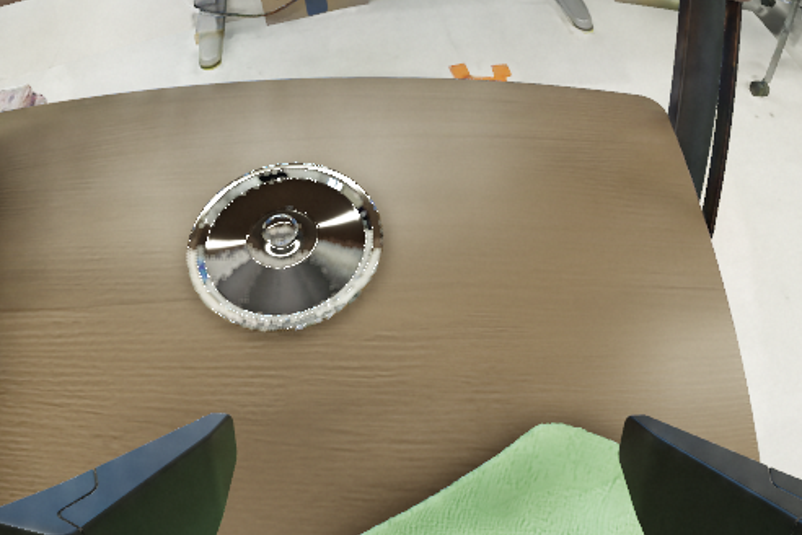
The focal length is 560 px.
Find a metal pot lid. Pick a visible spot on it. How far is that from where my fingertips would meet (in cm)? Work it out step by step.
Where the fingertips would meet: pixel (432, 443), depth: about 10.8 cm
Metal pot lid: pixel (281, 260), depth: about 26.0 cm
Ahead = object depth - fingertip depth = 26.0 - 10.8 = 15.2 cm
Right of the fingertips: about -6.2 cm
Down from the fingertips: about -5.2 cm
Distance = sqrt(ahead^2 + right^2 + down^2) = sqrt(15.2^2 + (-6.2)^2 + (-5.2)^2) = 17.2 cm
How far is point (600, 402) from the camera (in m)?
0.236
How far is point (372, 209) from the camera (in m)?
0.273
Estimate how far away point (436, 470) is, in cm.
22.3
